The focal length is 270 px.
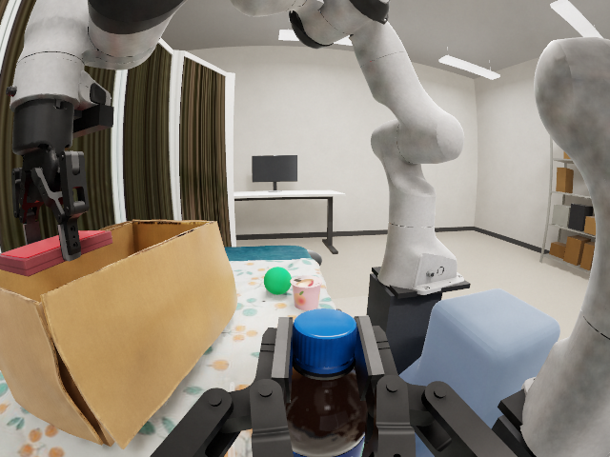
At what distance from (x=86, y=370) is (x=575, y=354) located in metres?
0.420

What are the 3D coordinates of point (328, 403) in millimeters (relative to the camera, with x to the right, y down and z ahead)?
(11, 80, 105)

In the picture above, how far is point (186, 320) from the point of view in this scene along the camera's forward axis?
11.92 inches

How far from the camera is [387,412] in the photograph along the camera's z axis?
2.97 inches

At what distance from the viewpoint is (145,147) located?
108.4 cm

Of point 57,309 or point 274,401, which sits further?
point 57,309

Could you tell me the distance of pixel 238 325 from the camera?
43.8 centimetres

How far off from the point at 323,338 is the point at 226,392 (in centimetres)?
4.5

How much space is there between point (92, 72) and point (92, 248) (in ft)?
3.234

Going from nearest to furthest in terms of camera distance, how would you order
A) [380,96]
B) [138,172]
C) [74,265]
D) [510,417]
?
[510,417] < [74,265] < [380,96] < [138,172]

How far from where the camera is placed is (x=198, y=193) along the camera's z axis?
1.577 m

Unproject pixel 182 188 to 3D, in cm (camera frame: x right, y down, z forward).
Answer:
(-70.5, -23.3, 143.4)

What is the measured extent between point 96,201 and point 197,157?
79.0 cm

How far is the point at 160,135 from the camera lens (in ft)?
4.007

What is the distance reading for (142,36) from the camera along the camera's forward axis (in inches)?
7.19

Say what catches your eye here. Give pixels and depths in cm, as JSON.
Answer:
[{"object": "pink round container", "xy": [311, 287], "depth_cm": 48.0}, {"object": "red rectangular box", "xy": [30, 253], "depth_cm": 15.9}, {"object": "green round ball", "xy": [274, 275], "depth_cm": 53.9}]

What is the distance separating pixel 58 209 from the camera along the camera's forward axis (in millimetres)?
177

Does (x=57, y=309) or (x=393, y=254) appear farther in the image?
(x=393, y=254)
